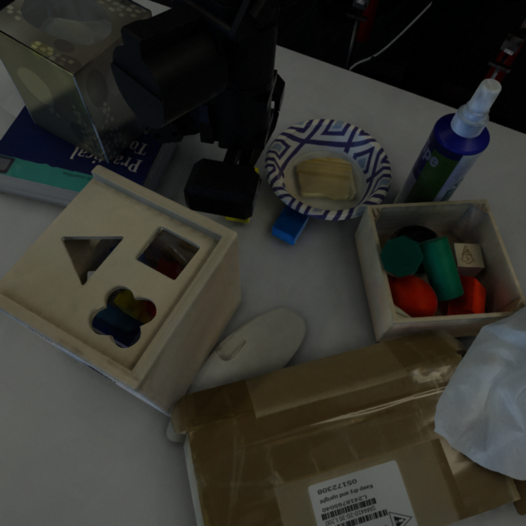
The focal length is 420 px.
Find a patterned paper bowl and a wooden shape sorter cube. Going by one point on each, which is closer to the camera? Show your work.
Patterned paper bowl: at (296, 148), depth: about 53.6 cm
Wooden shape sorter cube: at (102, 221), depth: about 34.5 cm
Compare the depths: 34.5 < 53.6
Closer to the camera: wooden shape sorter cube
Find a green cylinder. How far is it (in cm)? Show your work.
Position in the image: (448, 272)
Edge pixels: (431, 239), (450, 299)
Span in the image = sqrt((450 - 431)^2 + (299 - 239)^2) = 63 px
True span: about 6.2 cm
Distance from the camera = focal length * true span / span in the image = 420 * 6.2 / 63 = 41.3 cm
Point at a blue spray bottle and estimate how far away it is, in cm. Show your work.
Position in the image: (435, 159)
Edge pixels: (419, 154), (464, 178)
Span in the image = sqrt((464 - 419)^2 + (178 - 154)^2) = 51 px
True span: about 5.0 cm
Distance from the camera = focal length * true span / span in the image = 420 * 5.0 / 51 = 41.2 cm
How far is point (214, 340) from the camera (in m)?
0.42
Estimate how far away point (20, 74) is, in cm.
42.5
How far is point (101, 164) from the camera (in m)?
0.48
